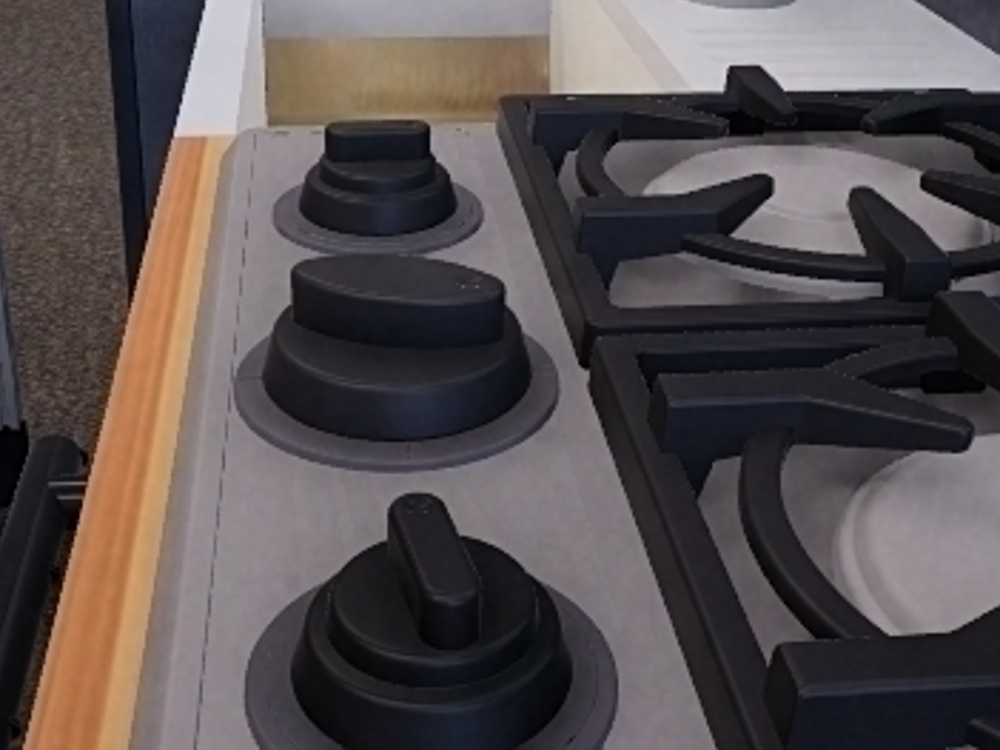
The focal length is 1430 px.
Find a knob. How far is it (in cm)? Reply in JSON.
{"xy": [440, 605], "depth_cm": 16.9}
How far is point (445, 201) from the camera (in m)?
0.322
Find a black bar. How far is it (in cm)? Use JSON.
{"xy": [32, 557], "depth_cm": 31.9}
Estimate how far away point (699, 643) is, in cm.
18.6
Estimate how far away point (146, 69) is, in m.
1.138
